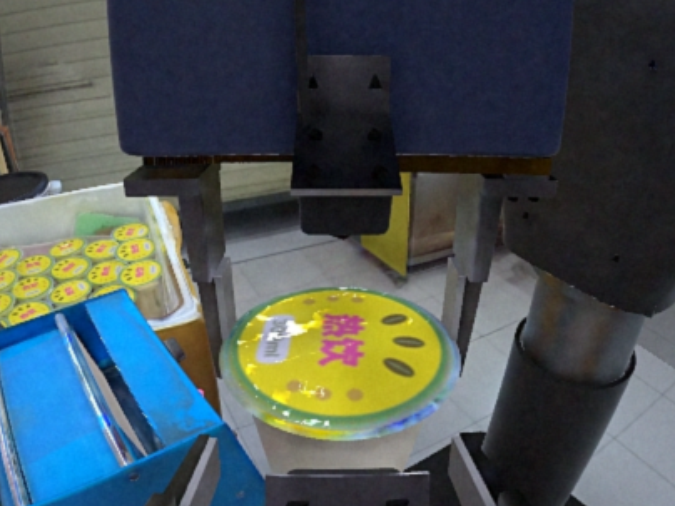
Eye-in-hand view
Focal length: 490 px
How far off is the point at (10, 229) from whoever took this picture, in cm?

About 93.8 centimeters

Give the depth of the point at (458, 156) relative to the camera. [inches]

About 6.1 inches

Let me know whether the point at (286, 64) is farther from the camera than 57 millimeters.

Yes

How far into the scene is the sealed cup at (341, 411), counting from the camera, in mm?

About 157 millimeters

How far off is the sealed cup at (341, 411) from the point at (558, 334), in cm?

About 40.0 centimeters

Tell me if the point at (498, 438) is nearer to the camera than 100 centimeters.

Yes

